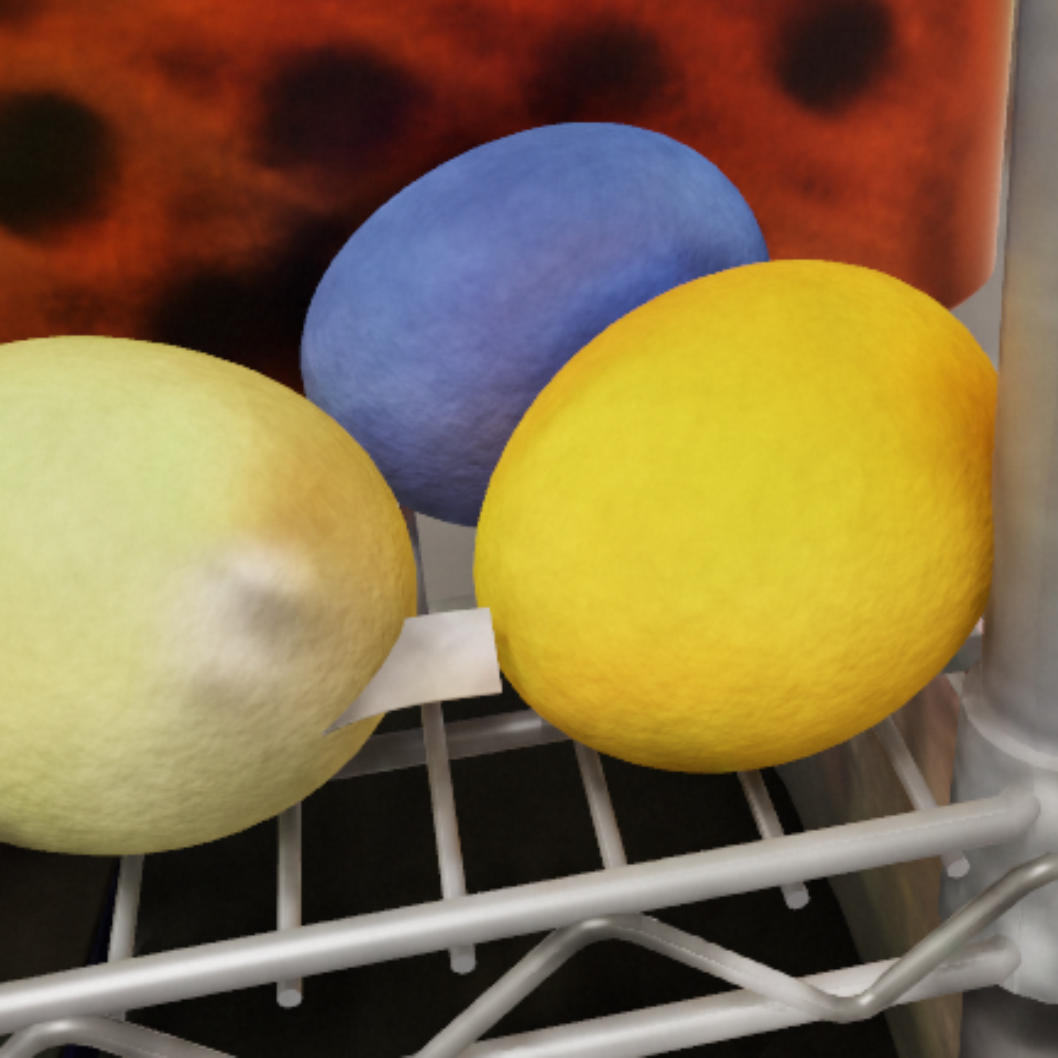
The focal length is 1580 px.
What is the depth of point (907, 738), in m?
0.471
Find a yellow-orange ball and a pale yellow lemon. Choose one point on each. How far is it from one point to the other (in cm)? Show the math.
Yellow-orange ball: at (664, 549), depth ≈ 17.5 cm
Pale yellow lemon: at (18, 611), depth ≈ 16.8 cm
Difference in the image plane ≈ 6.9 cm
Depth difference = 17.5 - 16.8 = 0.7 cm
Total distance = √(difference in the image plane² + depth difference²) = √(6.9² + 0.7²) = 6.9 cm
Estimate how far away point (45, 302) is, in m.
0.241
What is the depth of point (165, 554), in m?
0.169
